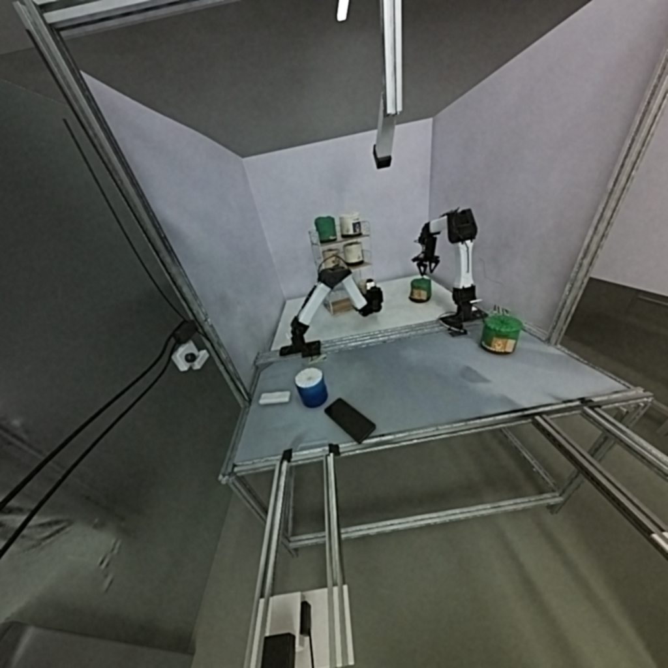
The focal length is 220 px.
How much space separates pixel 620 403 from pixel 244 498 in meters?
1.138

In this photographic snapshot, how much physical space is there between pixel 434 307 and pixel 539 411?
0.725 meters

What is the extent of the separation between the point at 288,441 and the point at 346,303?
985 mm

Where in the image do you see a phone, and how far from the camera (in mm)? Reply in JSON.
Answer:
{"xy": [358, 432], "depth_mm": 641}

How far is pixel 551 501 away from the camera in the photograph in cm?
90.3

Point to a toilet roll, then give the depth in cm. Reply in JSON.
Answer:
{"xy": [310, 386], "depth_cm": 70.6}

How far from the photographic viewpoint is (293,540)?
37.24 inches

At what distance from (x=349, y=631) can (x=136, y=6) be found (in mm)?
1071

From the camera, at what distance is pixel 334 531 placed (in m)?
0.465

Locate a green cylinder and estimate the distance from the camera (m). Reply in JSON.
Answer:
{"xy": [416, 296], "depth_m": 1.283}

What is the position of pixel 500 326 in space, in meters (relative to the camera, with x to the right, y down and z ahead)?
(0.601, -0.027, 0.783)

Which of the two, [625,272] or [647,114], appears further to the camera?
[625,272]

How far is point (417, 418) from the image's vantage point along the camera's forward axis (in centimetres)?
65.9

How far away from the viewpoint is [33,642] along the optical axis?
46.1 cm

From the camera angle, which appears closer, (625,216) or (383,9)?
(383,9)

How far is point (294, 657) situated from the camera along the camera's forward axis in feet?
0.938

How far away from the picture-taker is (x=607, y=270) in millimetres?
1253

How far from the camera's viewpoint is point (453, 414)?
0.649 m

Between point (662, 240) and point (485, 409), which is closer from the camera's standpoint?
point (485, 409)

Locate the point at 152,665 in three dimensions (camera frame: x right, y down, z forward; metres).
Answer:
(-0.566, 1.031, 0.673)

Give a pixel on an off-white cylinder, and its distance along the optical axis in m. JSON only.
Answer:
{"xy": [352, 230], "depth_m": 1.189}
